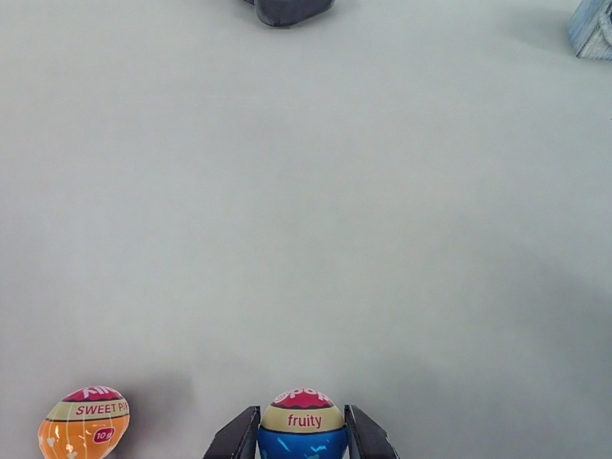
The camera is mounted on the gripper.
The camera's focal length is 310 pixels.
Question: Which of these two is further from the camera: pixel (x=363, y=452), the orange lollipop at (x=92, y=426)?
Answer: the orange lollipop at (x=92, y=426)

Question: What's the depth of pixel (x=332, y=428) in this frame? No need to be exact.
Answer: 8 cm

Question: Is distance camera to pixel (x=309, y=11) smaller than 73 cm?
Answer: yes

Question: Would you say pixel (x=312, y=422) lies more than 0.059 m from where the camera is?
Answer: yes

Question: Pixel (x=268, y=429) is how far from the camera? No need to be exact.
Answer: 8 cm

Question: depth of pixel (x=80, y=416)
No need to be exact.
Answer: 10 cm

